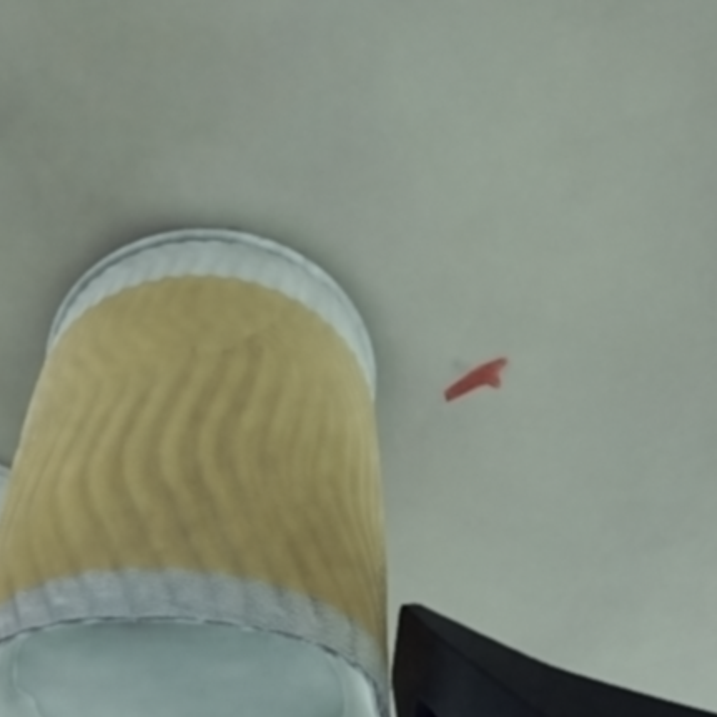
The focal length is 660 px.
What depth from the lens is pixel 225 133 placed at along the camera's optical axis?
114 mm

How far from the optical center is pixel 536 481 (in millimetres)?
164

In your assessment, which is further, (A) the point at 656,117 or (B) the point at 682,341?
(B) the point at 682,341

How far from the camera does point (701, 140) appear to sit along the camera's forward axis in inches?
5.01

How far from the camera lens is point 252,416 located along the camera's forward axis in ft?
0.262

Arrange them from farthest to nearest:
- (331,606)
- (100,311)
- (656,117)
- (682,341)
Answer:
(682,341)
(656,117)
(100,311)
(331,606)

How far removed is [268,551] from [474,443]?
0.321ft

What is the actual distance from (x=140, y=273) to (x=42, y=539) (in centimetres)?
5.9

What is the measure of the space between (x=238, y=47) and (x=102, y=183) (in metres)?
0.036

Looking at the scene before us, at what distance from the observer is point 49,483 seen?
2.76 inches

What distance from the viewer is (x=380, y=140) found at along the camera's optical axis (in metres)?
0.119

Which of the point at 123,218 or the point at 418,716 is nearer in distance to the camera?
the point at 418,716

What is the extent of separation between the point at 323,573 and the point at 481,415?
9.1cm

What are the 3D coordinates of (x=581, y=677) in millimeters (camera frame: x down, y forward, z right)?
(28, 52, 21)

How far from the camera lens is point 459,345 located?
5.59 inches

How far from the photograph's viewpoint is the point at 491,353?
0.472 ft

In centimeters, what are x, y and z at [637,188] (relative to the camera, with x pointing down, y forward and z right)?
(-3.6, 13.1, 6.1)
